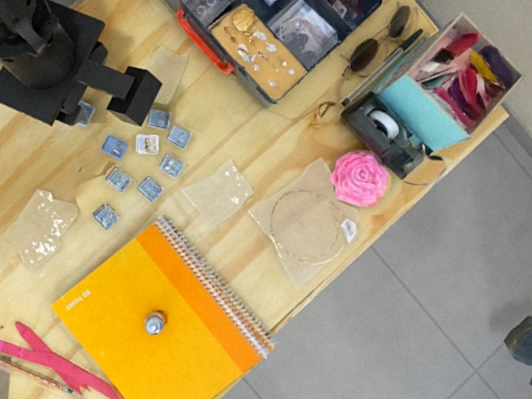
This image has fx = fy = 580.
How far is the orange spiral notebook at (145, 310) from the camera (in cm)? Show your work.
Real span ~ 19.1 cm
Edges: (106, 261), (214, 397)
Span in pixels = sqrt((214 - 106)**2 + (397 - 261)**2) = 174 px
Depth = focal length * real span / span in pixels = 580 * 19.1 / 174 = 63.7 cm
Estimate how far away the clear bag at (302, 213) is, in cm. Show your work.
Real span ~ 10.2 cm
Edges: (284, 187), (333, 258)
Span in pixels = sqrt((333 - 284)**2 + (258 - 187)**2) = 86 px
Depth = focal length * real span / span in pixels = 580 * 10.2 / 86 = 68.8 cm
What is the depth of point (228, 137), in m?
0.680
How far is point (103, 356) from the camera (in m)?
0.623
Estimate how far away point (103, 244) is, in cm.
65.3
